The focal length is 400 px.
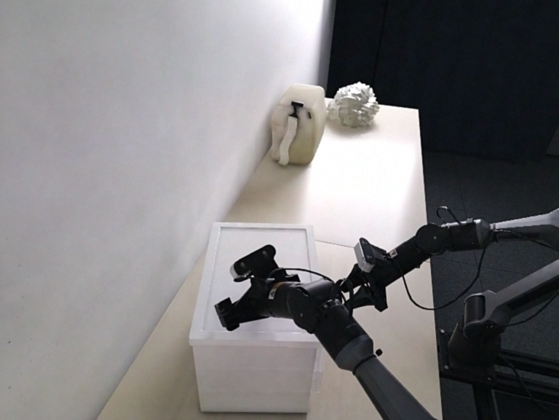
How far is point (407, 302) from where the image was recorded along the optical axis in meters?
1.113

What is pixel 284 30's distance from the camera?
175.4 centimetres

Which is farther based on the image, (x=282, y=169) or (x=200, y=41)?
(x=282, y=169)

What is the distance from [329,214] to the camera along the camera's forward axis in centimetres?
144.9

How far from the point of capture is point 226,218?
4.598 ft

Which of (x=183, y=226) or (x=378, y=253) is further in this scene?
(x=183, y=226)

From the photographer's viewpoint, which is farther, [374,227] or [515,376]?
[374,227]

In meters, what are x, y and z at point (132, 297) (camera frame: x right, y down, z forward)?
(-0.320, 0.189, 0.869)

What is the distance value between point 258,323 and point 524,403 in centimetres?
63.8

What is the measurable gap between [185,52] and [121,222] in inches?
16.32

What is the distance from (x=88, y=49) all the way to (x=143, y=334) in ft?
2.097

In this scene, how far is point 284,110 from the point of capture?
1.650 m

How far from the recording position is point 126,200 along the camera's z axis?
78.1 centimetres

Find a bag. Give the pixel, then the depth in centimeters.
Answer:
(294,124), 163.2 centimeters

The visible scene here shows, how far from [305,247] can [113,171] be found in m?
0.443

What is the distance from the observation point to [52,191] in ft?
1.933

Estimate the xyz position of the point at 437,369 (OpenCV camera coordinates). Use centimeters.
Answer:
(37.2, 37.5, 94.3)

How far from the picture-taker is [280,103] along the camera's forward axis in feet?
5.448
